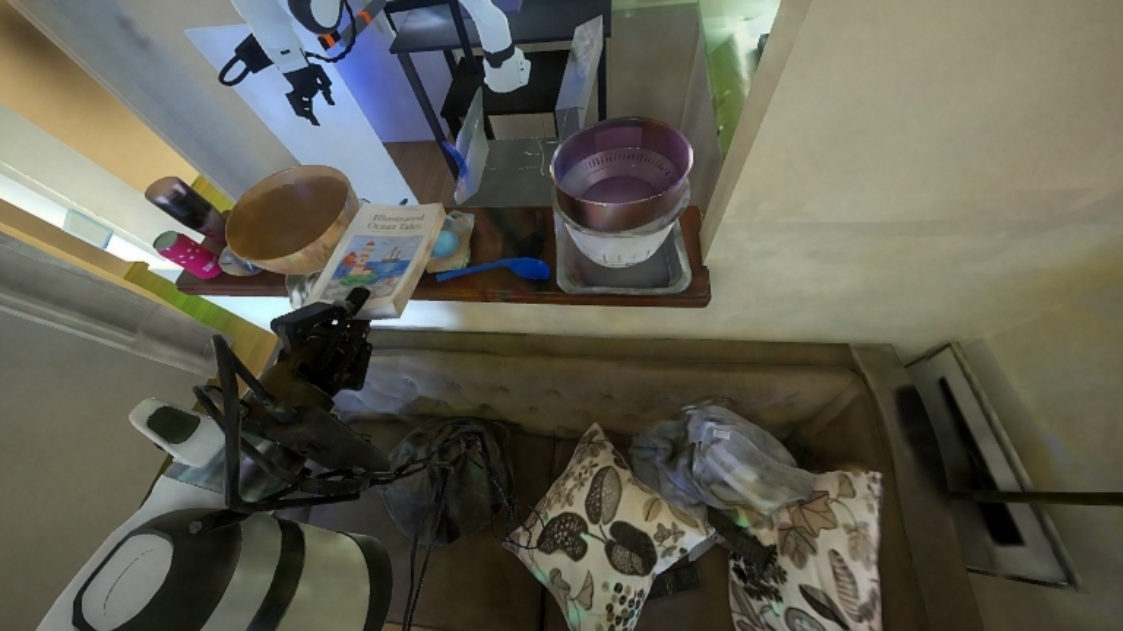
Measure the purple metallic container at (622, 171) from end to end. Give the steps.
Physical span: about 23.6 cm
Endpoints: (555, 188), (692, 158)
Apparent span = sqrt((692 - 555)^2 + (188 - 158)^2) = 140 px
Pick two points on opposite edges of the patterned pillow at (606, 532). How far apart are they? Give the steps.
Physical span: about 35.8 cm
Endpoints: (554, 596), (646, 486)
Apparent span = sqrt((646 - 554)^2 + (596 - 486)^2) = 143 px
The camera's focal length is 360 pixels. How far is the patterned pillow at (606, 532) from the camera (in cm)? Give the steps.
Depth = focal length * physical span / apparent span = 360 * 35.8 / 143 = 90.1 cm
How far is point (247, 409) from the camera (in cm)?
32.3
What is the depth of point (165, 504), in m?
0.274
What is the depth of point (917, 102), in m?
0.441
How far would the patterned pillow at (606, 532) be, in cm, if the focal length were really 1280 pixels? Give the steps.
Depth = focal length * physical span / apparent span = 1280 * 35.8 / 143 = 320.4 cm
